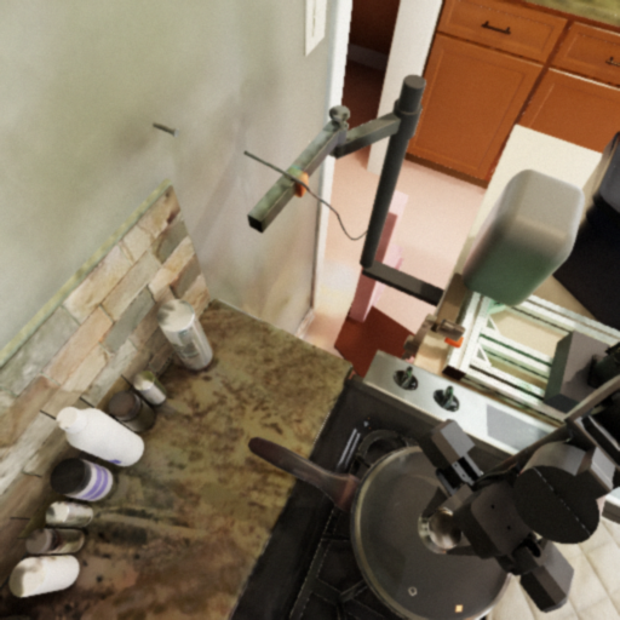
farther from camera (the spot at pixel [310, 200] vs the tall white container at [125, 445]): the spot at pixel [310, 200]
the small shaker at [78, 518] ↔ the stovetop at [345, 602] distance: 374mm
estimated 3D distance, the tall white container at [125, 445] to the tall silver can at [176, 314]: 195mm
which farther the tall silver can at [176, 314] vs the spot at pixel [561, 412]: the spot at pixel [561, 412]
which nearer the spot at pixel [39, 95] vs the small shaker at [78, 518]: the spot at pixel [39, 95]
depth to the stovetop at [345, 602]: 540mm
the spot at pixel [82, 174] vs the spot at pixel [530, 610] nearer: the spot at pixel [82, 174]
